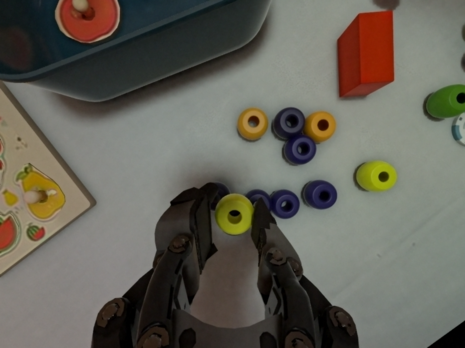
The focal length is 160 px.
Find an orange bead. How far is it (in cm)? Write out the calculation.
Location: (246, 129)
Edges: (247, 139), (257, 108)
Size in pixels = √((257 − 247)² + (139 − 108)²) = 33 px
Actual size ≈ 3.1 cm
Depth = focal length × actual size ÷ size in pixels = 160 × 3.1 ÷ 33 = 15.0 cm
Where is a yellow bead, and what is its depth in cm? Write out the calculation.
Location: (240, 201)
Edges: (231, 234), (236, 193)
Size in pixels = √((236 − 231)² + (234 − 193)²) = 41 px
Actual size ≈ 2.9 cm
Depth = focal length × actual size ÷ size in pixels = 160 × 2.9 ÷ 41 = 11.3 cm
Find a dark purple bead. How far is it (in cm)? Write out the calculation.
Location: (289, 112)
Edges: (282, 109), (295, 135)
Size in pixels = √((295 − 282)² + (135 − 109)²) = 29 px
Actual size ≈ 2.9 cm
Depth = focal length × actual size ÷ size in pixels = 160 × 2.9 ÷ 29 = 16.0 cm
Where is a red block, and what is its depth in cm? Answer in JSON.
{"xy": [361, 71], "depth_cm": 14.1}
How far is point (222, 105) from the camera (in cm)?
17.3
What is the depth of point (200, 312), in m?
0.185
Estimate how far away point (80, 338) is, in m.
0.188
